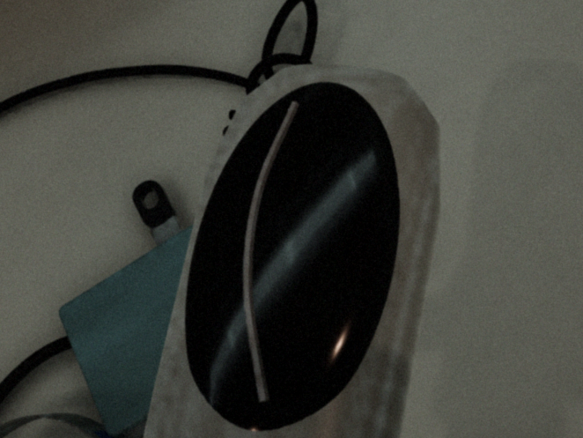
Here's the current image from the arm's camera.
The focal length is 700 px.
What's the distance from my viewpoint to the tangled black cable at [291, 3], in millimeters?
289 millimeters
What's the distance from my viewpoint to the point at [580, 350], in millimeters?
235 millimeters
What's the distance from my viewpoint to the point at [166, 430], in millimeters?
99 millimeters
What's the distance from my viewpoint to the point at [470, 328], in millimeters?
246 millimeters
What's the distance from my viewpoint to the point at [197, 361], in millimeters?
99 millimeters
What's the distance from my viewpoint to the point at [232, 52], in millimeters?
315 millimeters
